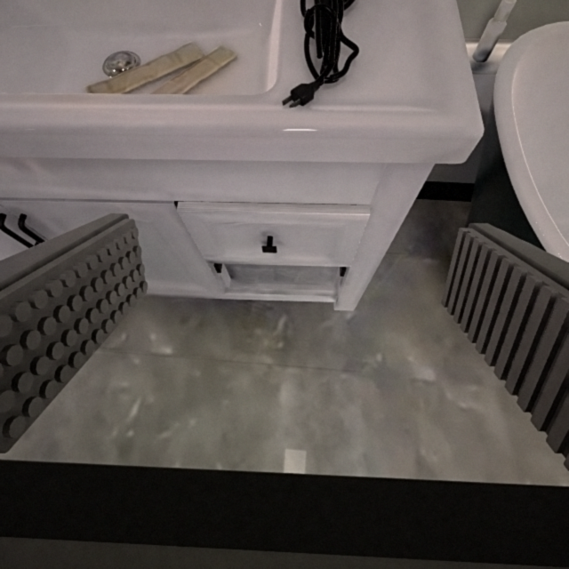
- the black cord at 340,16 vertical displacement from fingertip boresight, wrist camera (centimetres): 13.9 up
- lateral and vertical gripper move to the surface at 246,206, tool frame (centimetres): 7.9 to the left and 8.9 down
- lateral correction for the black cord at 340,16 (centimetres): 4.5 to the right
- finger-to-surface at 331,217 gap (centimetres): 44.4
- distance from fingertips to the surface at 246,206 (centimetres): 44.7
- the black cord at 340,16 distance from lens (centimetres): 39.7
